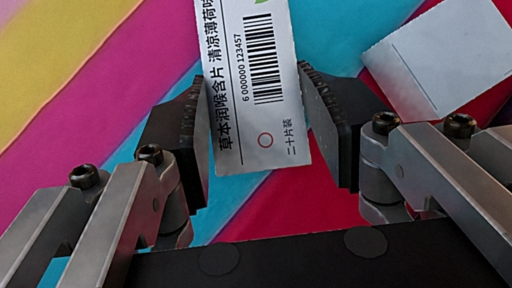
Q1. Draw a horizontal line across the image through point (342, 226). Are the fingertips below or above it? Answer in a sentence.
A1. The fingertips appear above point (342, 226) in the image.

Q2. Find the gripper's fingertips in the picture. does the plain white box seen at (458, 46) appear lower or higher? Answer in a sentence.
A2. In the picture, the plain white box seen at (458, 46) appears higher than the gripper's fingertips.

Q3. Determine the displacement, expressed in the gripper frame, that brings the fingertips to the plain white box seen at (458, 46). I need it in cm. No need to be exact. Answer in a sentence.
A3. To bring the fingertips to the plain white box seen at (458, 46), the gripper must move 8 cm to the right, 1 cm up and 1 cm forward.

